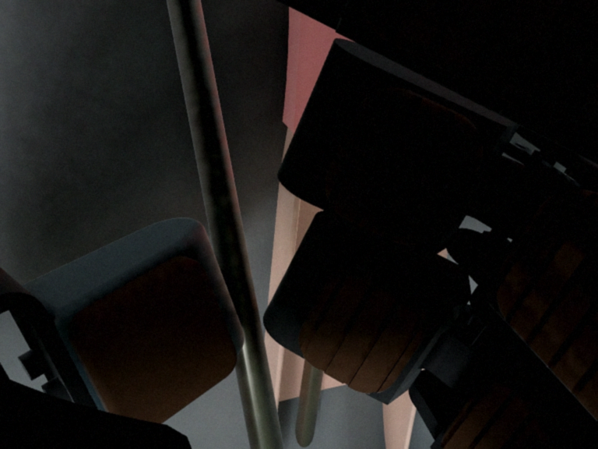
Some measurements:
<question>How far back from the lens is the metal chopstick at (223, 224) (centimeters)?</question>
<answer>9.5 cm</answer>
<question>Which is further into the scene, the point at (575, 187) or the point at (22, 402)?</question>
<answer>the point at (575, 187)</answer>
<question>For this image, determine the depth of the point at (174, 22). I need it in centimeters.</question>
<answer>8.9 cm</answer>
<question>What's the range from the camera to the point at (169, 242) (centimeters)?</question>
<answer>8.4 cm</answer>
